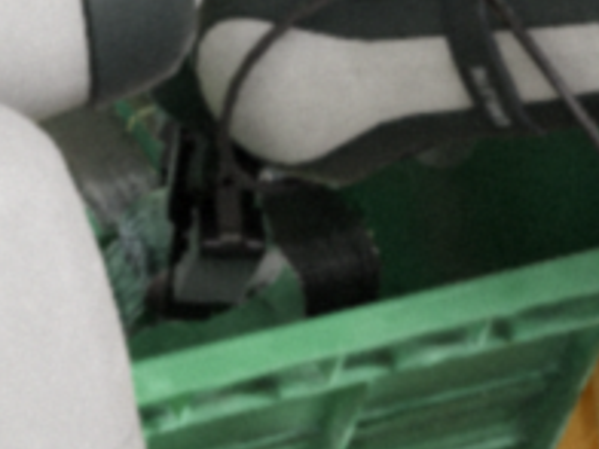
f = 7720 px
<question>Determine whether the spot at 65,245 or the spot at 429,245 is closer to the camera.</question>
<answer>The spot at 65,245.</answer>
<question>Determine whether the spot at 135,190 or the spot at 160,32 is closer to the camera.</question>
<answer>The spot at 160,32.</answer>
<question>Tell me the distance from the camera to the spot at 227,212.</question>
<answer>Approximately 3.07 meters.</answer>
<question>At what distance from the camera does the spot at 187,224 appear?</question>
<answer>Approximately 3.11 meters.</answer>
